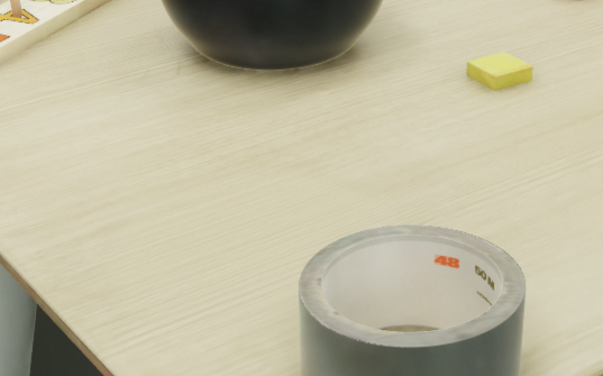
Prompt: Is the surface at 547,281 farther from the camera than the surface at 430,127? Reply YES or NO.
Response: NO

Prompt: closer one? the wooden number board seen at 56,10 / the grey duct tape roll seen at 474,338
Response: The grey duct tape roll

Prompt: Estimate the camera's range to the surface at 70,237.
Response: 65.4 centimeters

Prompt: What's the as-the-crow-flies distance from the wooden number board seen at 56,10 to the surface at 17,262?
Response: 34.0 centimeters

